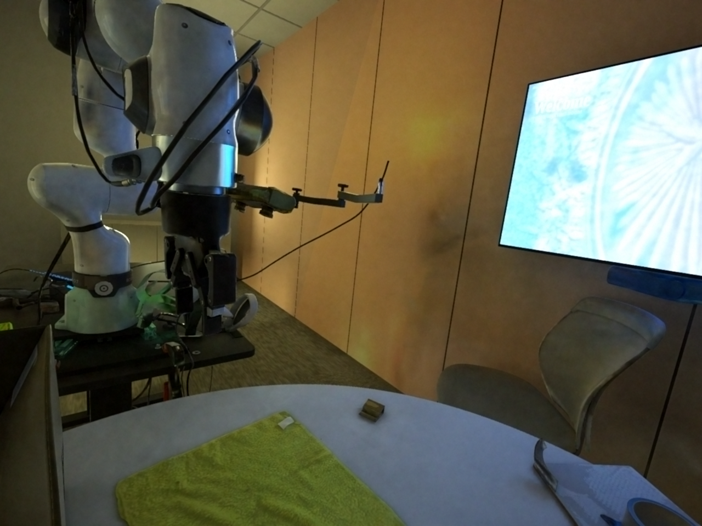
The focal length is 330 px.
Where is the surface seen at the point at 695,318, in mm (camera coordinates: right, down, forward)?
(1136, 182, 1094)

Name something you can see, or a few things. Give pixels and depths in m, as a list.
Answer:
- chair (581, 361): 1.170 m
- metal block (372, 413): 0.739 m

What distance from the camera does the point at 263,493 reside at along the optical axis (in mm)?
515

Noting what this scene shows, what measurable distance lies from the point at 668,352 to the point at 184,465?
4.926 ft

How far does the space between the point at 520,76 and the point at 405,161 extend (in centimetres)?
75.3

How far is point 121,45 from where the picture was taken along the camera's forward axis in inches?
19.87

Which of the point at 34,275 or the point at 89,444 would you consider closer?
the point at 89,444

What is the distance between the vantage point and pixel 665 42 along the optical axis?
1133 millimetres

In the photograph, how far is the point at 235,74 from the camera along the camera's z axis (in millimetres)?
355

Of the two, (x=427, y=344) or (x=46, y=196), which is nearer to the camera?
(x=46, y=196)

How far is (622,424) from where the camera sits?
1.254 metres

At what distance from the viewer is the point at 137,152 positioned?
0.343 meters

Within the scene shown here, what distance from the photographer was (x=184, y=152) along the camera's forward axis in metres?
0.336

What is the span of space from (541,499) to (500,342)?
1142 mm

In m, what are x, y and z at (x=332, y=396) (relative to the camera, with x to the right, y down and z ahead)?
(-0.046, 0.323, 0.798)

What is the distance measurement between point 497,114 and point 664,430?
1.442m

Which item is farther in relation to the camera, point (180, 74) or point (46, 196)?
point (46, 196)

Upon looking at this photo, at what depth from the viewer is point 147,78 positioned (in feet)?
1.154
